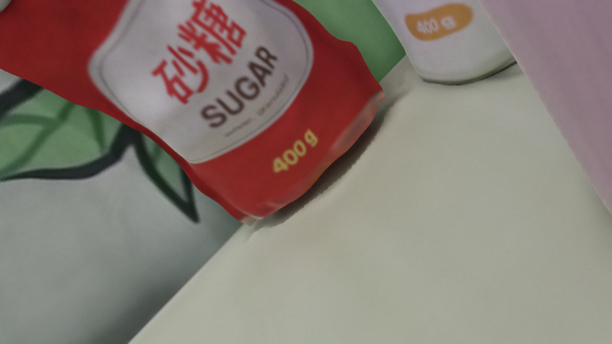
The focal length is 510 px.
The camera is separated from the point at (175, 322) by 29.6cm.
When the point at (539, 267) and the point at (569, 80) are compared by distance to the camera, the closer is the point at (569, 80).
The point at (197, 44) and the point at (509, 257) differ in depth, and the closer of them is the point at (509, 257).
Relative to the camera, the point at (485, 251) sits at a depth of 17.2cm.
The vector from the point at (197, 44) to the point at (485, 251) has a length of 14.1cm.
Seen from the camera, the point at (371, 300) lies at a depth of 19.5cm.
